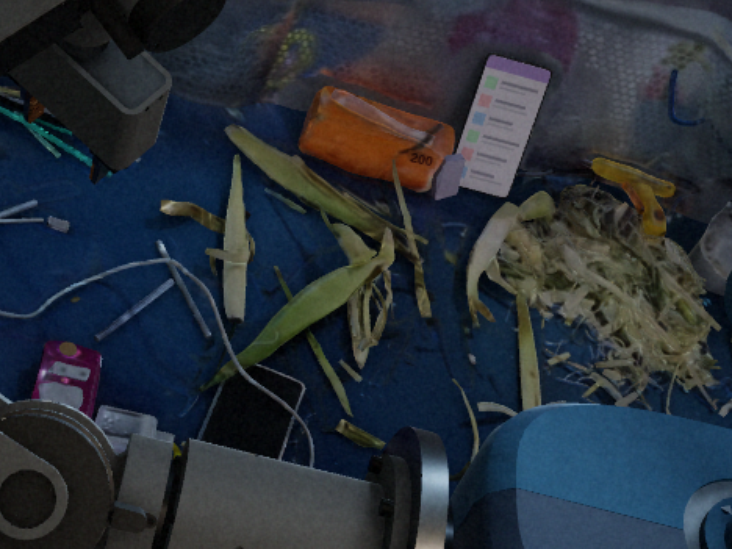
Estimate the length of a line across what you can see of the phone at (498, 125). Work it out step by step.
Physical span: about 16.3 cm
Edge pixels: (476, 192), (520, 61)
Apparent span = sqrt((520 - 476)^2 + (192 - 61)^2) = 138 px
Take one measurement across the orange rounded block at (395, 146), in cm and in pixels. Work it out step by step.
Physical span: about 18.7 cm
Edge pixels: (306, 117), (462, 169)
Apparent span = sqrt((462 - 306)^2 + (169 - 117)^2) = 164 px
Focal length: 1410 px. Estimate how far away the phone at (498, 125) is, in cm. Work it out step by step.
Distance from the camera = focal length * physical span / apparent span = 1410 * 16.3 / 138 = 166.5 cm
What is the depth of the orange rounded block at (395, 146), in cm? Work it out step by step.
Distance from the camera = focal length * physical span / apparent span = 1410 * 18.7 / 164 = 160.8 cm
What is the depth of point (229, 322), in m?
1.432
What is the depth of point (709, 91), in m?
1.616
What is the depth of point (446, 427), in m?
1.409
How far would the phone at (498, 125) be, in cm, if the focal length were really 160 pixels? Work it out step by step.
Distance from the camera = focal length * physical span / apparent span = 160 * 16.3 / 138 = 18.9 cm
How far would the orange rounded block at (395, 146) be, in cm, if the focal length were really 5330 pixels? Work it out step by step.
Distance from the camera = focal length * physical span / apparent span = 5330 * 18.7 / 164 = 607.8 cm
